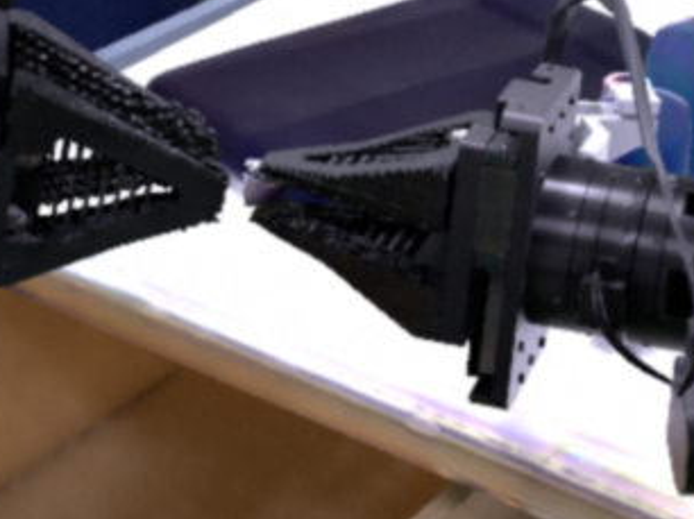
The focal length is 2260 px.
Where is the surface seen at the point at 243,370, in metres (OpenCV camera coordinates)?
(-0.042, 0.045, 0.917)

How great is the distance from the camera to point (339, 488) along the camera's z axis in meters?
1.124

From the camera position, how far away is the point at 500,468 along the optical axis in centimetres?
85.1

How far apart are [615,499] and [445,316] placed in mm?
137

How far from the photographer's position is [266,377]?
35.83 inches

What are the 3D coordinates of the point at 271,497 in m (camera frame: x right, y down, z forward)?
(-0.038, 0.118, 1.117)

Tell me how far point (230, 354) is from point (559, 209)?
23.8 centimetres

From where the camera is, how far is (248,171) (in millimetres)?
759

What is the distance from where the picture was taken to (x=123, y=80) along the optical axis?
0.760 m

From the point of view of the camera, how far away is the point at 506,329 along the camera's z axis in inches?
28.49

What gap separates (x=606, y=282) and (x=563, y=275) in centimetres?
1.5

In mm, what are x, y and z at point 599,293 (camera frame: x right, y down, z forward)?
(78, 11, 698)

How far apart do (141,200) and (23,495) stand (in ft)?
1.376

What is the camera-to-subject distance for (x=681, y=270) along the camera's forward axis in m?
0.705

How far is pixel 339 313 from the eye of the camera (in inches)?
36.77

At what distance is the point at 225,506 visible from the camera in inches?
43.70
